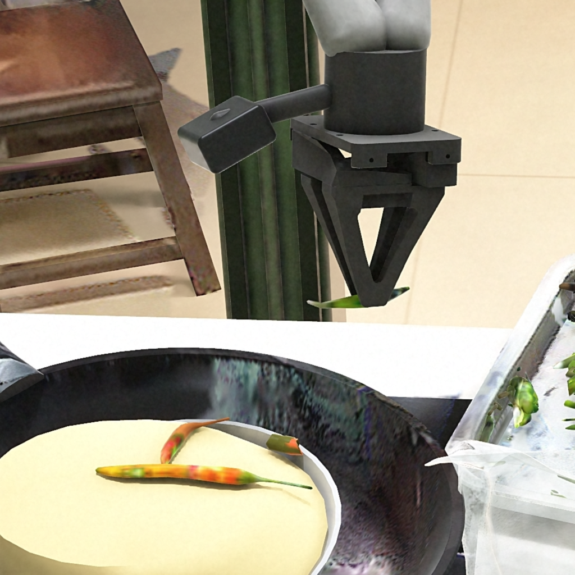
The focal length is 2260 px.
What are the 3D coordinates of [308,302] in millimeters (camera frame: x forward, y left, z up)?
(1281, -12, -8)

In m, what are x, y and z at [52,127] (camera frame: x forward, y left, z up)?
(2.881, 0.300, 0.205)

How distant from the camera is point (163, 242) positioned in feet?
9.86

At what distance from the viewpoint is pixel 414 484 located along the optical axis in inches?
48.87

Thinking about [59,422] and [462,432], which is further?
[462,432]

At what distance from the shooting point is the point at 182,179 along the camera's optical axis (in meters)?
2.95

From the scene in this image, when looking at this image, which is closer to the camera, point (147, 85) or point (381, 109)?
point (381, 109)

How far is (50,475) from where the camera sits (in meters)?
1.21

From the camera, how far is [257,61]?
196.8 cm

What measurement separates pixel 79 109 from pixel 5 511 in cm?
172.9

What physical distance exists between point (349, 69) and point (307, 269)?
0.86 meters

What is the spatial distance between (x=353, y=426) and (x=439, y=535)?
123 mm

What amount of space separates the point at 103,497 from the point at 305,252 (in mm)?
900

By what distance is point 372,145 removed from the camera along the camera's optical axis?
1.21m

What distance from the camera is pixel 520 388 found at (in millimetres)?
1465

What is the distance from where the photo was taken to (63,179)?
10.482ft

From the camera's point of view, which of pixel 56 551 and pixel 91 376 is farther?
pixel 91 376

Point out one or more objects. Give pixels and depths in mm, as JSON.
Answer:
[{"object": "green chili", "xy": [347, 302], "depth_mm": 1279}, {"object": "long chili", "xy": [205, 471], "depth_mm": 1199}, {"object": "small curved chili", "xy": [185, 431], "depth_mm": 1240}]
